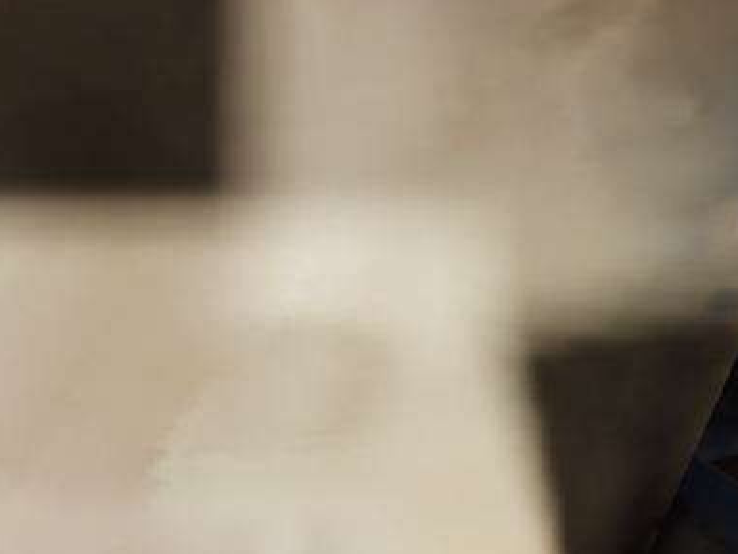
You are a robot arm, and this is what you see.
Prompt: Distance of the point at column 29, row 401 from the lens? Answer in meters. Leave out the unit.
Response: 0.085

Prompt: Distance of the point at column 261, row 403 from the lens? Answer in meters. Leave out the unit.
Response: 0.087

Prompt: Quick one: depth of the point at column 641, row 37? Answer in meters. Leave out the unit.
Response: 0.069

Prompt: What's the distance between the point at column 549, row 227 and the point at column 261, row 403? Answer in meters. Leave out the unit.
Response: 0.019

